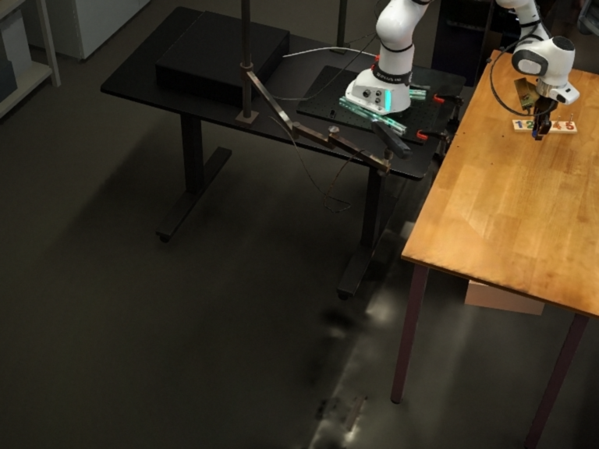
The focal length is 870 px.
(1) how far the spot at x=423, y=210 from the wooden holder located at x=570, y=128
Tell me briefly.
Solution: About 0.69 m.
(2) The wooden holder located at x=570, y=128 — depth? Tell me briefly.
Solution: Looks like 2.99 m.
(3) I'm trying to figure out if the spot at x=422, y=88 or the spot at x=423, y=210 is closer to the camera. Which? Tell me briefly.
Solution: Should be the spot at x=423, y=210.
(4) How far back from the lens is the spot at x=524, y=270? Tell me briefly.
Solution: Roughly 2.52 m.
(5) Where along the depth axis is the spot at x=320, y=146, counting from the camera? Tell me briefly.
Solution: Close to 2.88 m.
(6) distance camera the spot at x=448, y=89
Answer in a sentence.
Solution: It's about 3.14 m away.
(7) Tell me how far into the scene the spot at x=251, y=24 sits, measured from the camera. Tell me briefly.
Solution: 3.23 m, roughly.
